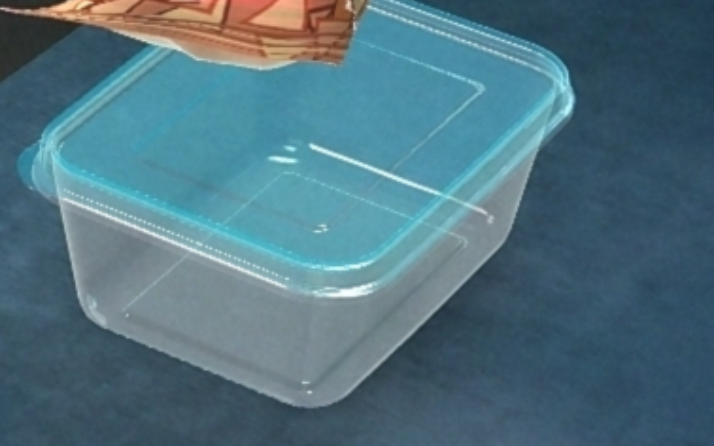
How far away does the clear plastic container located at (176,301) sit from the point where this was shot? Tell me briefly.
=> It's 98.3 cm away.
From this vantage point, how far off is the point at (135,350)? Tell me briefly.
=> 100.6 cm, roughly.
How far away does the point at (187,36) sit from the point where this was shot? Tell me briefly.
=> Its depth is about 91.6 cm.
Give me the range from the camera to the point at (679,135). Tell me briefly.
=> The camera is 112.2 cm from the point at (679,135).
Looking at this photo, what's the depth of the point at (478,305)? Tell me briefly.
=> Roughly 103.7 cm.
